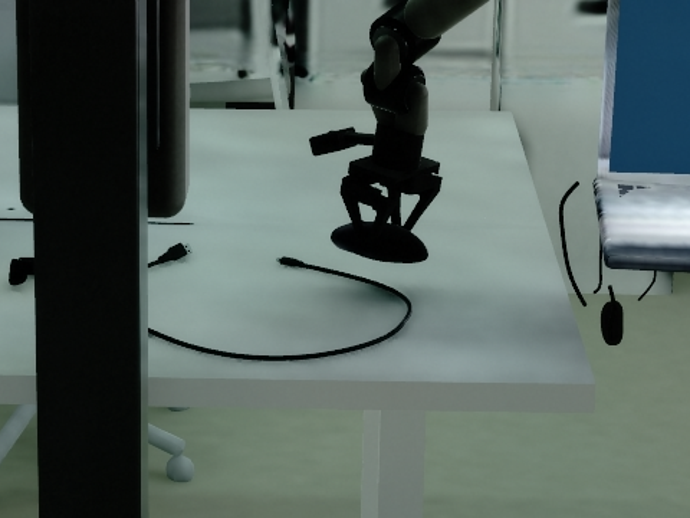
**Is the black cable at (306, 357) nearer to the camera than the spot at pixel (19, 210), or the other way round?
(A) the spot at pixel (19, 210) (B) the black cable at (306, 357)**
B

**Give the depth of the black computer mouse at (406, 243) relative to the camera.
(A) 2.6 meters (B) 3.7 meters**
A

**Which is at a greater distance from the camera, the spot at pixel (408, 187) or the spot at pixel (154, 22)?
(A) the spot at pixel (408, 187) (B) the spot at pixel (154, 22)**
A

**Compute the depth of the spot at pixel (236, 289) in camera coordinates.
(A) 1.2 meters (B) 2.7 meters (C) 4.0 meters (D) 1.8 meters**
B

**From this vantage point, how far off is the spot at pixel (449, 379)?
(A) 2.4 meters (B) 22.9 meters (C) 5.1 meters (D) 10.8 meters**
A

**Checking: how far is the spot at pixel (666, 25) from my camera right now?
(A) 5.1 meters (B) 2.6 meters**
B

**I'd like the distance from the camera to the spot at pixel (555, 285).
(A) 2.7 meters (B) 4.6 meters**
A

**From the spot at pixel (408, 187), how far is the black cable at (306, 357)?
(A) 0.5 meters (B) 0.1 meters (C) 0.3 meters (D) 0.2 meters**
C

